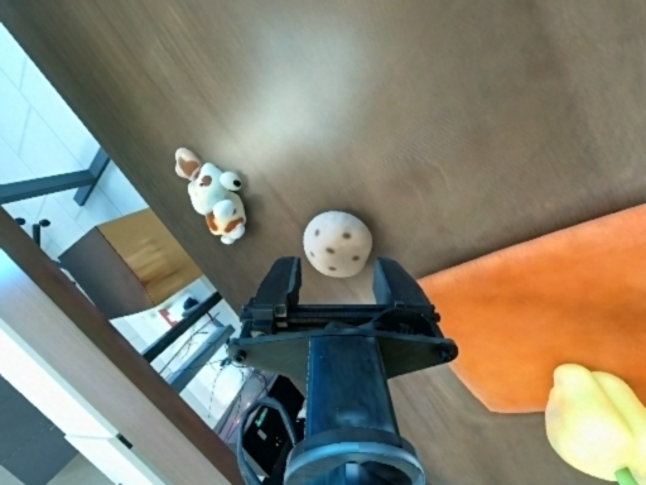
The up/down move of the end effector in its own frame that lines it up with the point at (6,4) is 183 mm up.
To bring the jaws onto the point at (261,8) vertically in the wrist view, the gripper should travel 154 mm up.
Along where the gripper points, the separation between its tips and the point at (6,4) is 165 mm.
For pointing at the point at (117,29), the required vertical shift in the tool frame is up.
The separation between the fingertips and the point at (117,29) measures 261 mm.
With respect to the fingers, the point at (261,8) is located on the left.
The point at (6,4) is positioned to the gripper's left.
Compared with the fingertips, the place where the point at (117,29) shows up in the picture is higher.
